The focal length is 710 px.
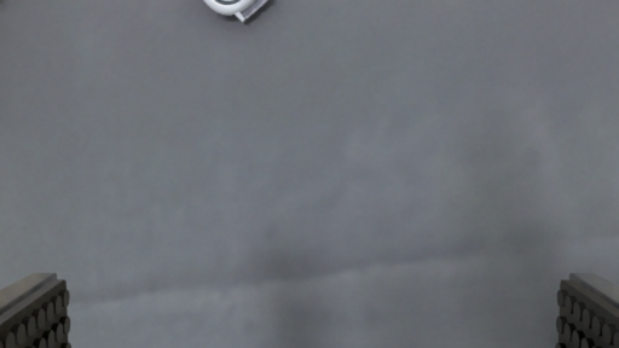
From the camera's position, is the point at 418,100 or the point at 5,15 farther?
the point at 5,15

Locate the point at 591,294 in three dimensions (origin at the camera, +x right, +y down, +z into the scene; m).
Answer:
(0.046, 0.020, 0.116)

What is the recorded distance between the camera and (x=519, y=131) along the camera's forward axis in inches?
11.23

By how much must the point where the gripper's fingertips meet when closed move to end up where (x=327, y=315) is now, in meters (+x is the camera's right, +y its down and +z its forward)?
(0.006, 0.030, 0.147)

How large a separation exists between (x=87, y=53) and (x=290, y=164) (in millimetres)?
103

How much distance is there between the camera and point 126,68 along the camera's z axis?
0.308 m

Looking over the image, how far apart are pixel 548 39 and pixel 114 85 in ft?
0.603

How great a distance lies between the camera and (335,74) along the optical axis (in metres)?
0.297

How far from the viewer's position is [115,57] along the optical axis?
30.9 cm

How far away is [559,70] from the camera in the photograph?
0.937ft

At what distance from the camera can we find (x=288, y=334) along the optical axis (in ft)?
0.949

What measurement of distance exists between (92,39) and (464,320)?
0.652ft

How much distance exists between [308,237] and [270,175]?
0.030 m

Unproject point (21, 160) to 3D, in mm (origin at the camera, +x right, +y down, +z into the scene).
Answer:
(-127, -6, 311)

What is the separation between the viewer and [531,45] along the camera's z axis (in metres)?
0.288

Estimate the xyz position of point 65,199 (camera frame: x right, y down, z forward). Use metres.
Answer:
(-0.105, 0.011, 0.306)

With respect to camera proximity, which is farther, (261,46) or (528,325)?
(261,46)

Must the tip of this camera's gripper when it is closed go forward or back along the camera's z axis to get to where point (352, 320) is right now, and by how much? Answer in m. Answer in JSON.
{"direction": "forward", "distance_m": 0.145}

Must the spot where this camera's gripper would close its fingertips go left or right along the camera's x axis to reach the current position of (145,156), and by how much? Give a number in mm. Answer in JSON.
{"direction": "left", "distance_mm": 71}

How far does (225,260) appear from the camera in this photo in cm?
29.5

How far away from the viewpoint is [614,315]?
0.343 feet

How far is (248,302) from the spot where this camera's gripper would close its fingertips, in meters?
0.155

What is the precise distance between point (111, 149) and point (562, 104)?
0.621 feet

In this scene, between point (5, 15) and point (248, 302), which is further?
point (5, 15)

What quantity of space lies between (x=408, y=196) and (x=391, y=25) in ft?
0.235
